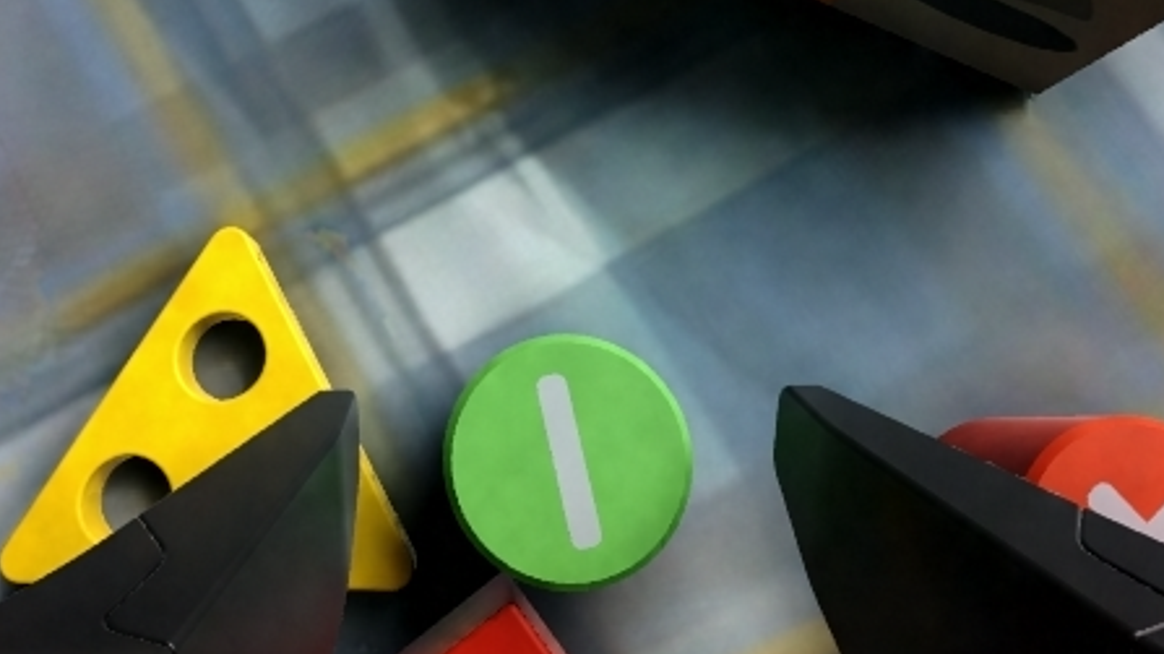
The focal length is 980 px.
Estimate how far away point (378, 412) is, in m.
0.140
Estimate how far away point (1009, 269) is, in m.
0.144
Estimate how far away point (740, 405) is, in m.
0.140
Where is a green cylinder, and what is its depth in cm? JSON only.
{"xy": [535, 488], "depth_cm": 10.8}
